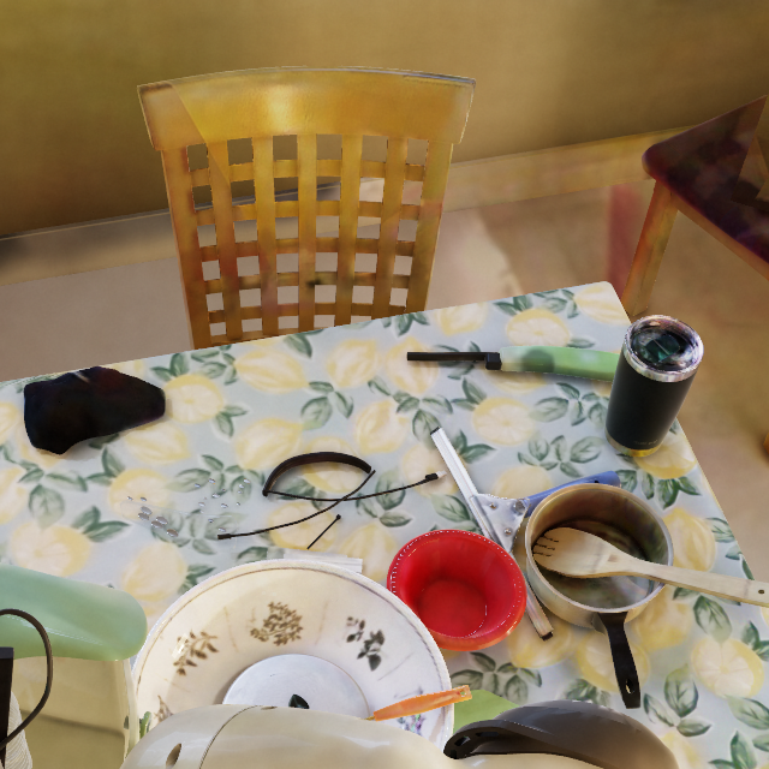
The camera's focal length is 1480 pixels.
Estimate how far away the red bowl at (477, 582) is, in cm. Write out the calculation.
True size ≈ 14.9 cm
Opposite edges: (417, 536), (506, 636)
Size in the image = sqrt((506 - 417)^2 + (636 - 536)^2) = 134 px
Depth = focal length * true size / size in the image = 1480 * 14.9 / 134 = 164.6 cm
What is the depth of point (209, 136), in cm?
193.2
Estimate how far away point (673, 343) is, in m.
1.685
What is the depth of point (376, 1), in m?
2.596
